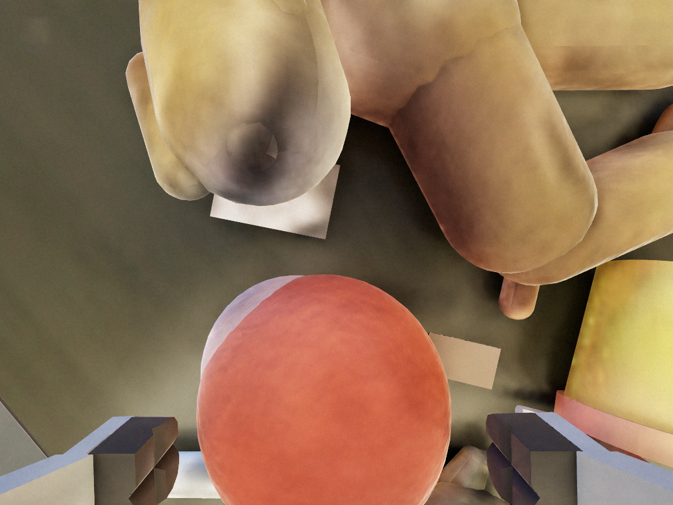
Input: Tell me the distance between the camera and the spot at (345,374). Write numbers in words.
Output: sixty-seven millimetres
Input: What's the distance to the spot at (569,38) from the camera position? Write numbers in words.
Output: ninety-eight millimetres
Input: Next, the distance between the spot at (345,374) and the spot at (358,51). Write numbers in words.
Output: eighty-four millimetres
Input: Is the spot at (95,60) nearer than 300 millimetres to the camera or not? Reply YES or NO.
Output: YES
